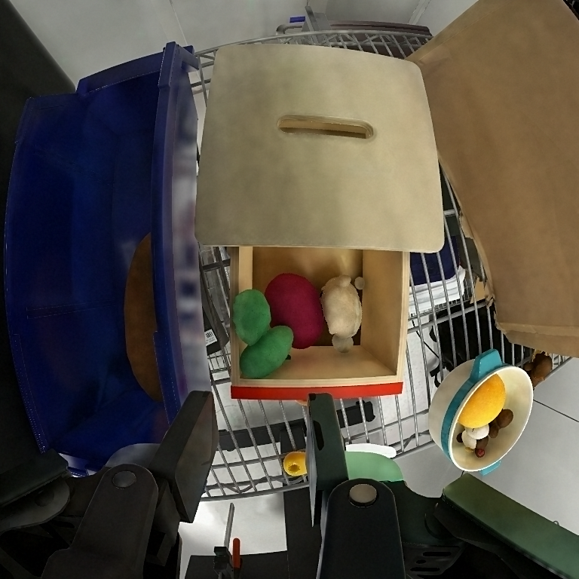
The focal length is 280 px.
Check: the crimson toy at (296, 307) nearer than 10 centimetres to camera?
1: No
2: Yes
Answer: 1
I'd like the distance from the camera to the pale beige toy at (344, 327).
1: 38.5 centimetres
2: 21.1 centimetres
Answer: 2
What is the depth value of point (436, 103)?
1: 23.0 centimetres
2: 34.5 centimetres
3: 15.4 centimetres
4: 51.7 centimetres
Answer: 1
